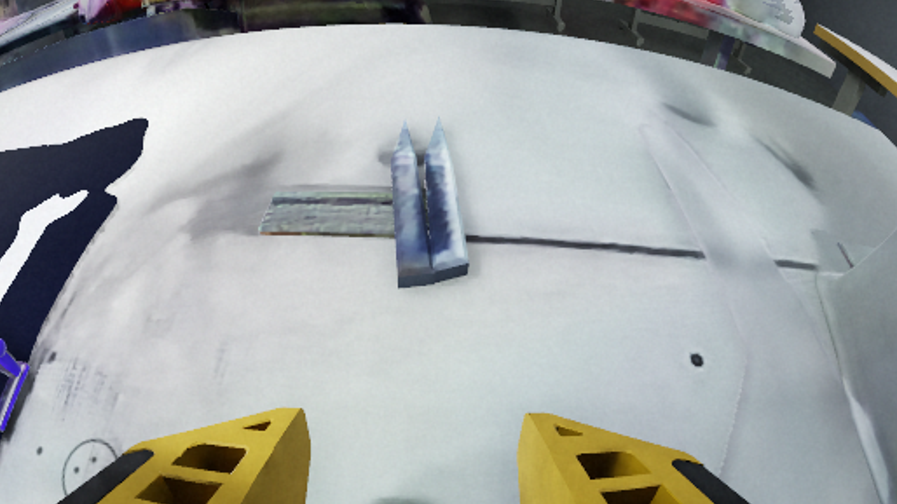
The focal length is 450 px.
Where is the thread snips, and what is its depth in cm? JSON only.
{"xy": [424, 267], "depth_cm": 14.4}
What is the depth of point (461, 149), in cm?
20.2
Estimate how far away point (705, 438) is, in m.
0.113
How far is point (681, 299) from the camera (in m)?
0.148
